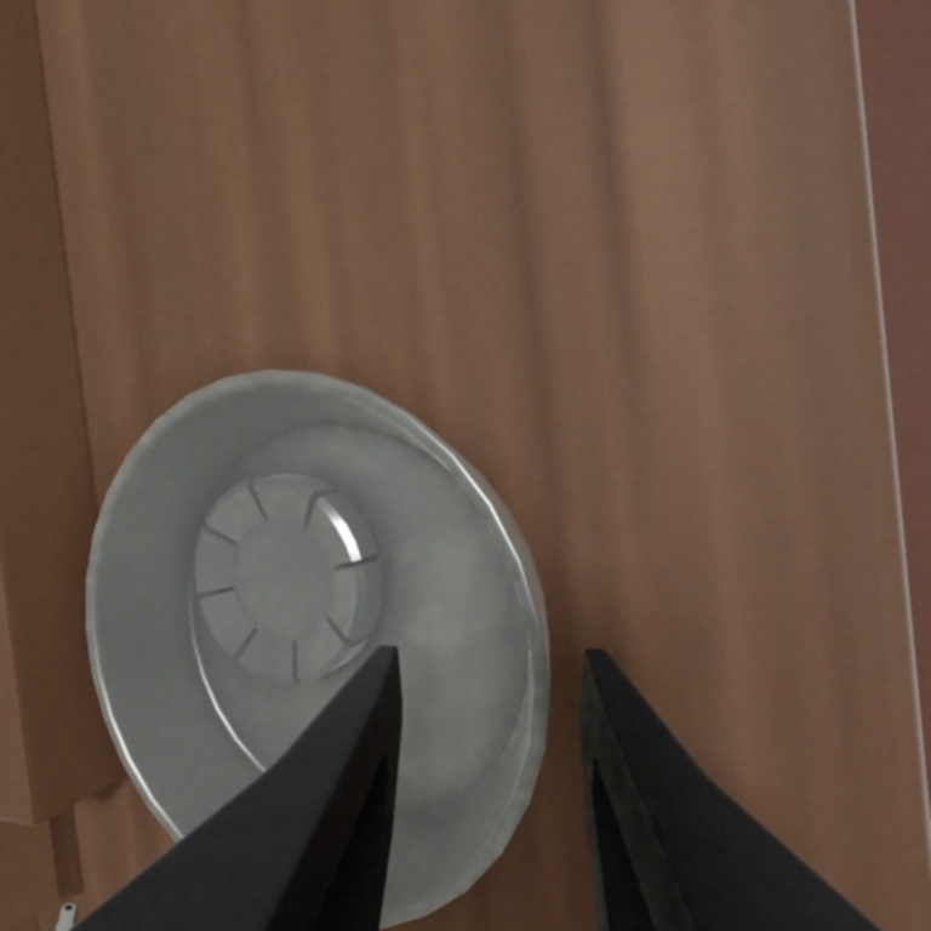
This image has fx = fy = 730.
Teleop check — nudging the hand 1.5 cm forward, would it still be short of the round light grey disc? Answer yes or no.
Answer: yes
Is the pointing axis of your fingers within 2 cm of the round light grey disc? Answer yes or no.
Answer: no
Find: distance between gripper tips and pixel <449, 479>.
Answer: I estimate 3.9 cm.
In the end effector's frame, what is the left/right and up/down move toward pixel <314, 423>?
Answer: You'd move 3.6 cm left and 1.7 cm up.
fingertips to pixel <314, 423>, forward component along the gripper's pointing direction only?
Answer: That'd be 4.9 cm.
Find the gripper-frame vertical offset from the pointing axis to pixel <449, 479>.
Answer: You'd move 1.3 cm up.
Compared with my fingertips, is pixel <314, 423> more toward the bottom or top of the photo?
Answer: Pixel <314, 423> is nearer the top of the photo than the fingertips.
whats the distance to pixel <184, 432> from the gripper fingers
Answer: The gap is 7.6 cm.
